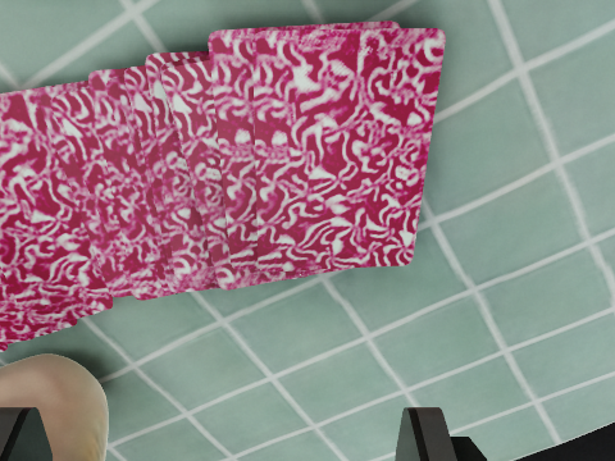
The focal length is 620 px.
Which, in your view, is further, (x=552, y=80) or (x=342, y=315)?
(x=342, y=315)

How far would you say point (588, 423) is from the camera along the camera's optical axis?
298 millimetres

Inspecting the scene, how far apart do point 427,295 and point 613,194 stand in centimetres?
7.6

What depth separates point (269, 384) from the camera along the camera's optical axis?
27.7 centimetres

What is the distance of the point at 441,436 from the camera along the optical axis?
116 millimetres

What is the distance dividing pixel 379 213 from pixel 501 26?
70 mm

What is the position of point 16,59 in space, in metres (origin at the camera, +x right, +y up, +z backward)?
(-0.093, 0.055, -0.192)

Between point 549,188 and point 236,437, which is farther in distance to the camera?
point 236,437

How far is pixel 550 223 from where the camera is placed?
23.4 cm

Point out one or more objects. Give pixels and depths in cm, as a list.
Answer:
- pink overlapping cards (132, 249): 22.7 cm
- pink card (349, 206): 21.2 cm

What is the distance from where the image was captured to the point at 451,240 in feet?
0.777

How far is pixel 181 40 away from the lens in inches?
7.51

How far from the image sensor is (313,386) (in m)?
0.278

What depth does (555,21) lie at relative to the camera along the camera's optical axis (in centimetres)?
19.2

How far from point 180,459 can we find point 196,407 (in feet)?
0.133

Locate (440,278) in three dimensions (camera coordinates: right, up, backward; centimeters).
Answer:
(5.2, -1.9, -24.6)

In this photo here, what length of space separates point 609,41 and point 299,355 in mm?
165

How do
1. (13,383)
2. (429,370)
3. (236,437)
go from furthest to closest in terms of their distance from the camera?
(236,437) > (429,370) > (13,383)
